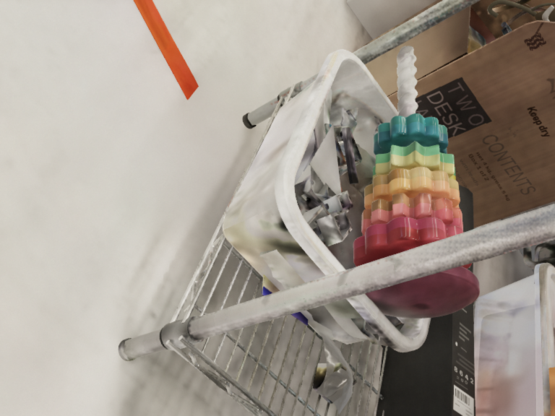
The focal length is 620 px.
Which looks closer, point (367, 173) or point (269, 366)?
point (269, 366)

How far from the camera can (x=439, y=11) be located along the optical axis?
2.882 feet

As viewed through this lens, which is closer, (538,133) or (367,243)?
(367,243)

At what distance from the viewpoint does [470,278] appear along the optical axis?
704 millimetres

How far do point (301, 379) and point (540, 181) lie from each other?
2.754 ft

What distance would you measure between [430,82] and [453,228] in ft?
1.991

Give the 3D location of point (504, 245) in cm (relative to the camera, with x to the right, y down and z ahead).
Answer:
(17.3, 2.8, 47.1)

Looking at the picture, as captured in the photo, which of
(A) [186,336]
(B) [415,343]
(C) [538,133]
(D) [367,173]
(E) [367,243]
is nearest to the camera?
(A) [186,336]

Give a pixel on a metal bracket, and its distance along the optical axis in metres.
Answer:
(327, 228), 0.705 metres

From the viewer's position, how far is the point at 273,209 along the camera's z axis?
2.333 ft

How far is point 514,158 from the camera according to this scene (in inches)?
53.18

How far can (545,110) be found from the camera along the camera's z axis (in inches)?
49.14

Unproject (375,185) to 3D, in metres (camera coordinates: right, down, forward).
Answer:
(0.124, -0.029, 0.783)

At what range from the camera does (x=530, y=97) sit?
1233 millimetres

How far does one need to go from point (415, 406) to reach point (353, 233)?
274 millimetres

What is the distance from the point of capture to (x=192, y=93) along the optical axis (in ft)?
3.392

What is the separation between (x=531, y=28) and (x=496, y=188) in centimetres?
40.8

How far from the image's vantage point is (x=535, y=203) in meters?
1.429
